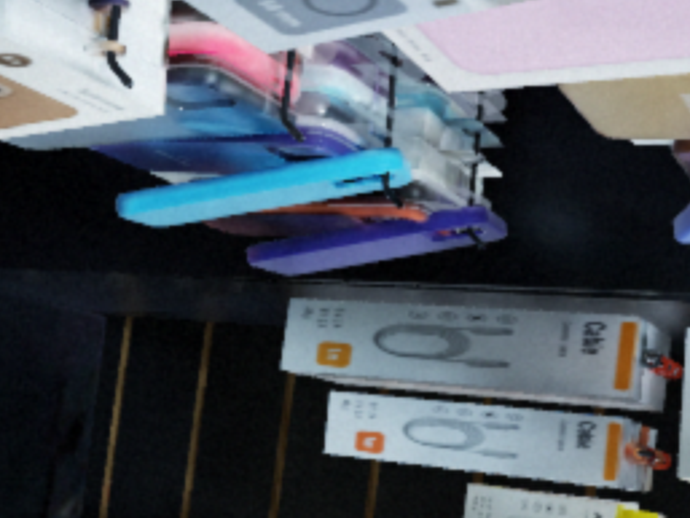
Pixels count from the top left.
1. What's the camera depth reading for the surface at (414, 489)?
A) 58cm
B) 106cm
B) 106cm
2. Can you tell how far the surface at (60, 46) is from the camera?
A) 25cm
B) 42cm
C) 15cm
B) 42cm
3. What is the depth value of the surface at (688, 226)?
A) 50cm
B) 24cm
C) 104cm
A) 50cm
4. As seen in the photo, which lies farther from the camera: the surface at (653, 95) or the surface at (304, 513)?
A) the surface at (304, 513)
B) the surface at (653, 95)
A) the surface at (304, 513)
5. what depth is the surface at (653, 1) at
A) 8cm
B) 36cm
C) 17cm
D) 76cm
B) 36cm
